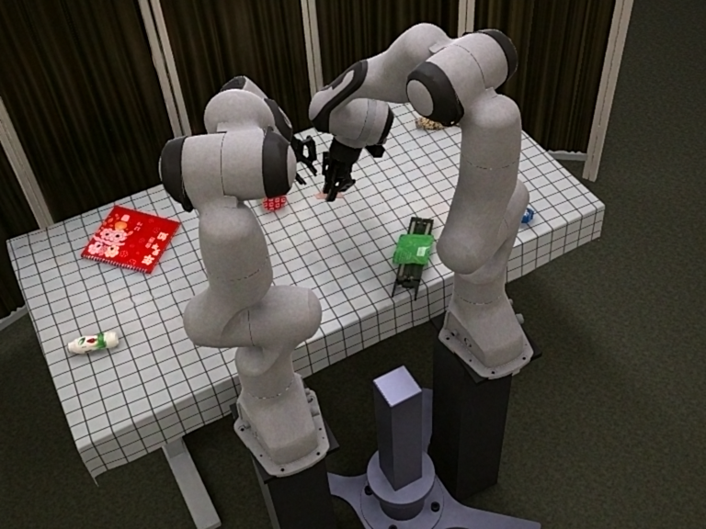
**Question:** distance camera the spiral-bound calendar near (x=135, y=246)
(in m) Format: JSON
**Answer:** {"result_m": 2.17}

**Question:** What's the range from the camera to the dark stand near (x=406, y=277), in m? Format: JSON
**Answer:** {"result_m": 2.03}

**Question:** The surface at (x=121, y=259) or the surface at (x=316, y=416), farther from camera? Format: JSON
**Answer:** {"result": "surface at (x=121, y=259)"}

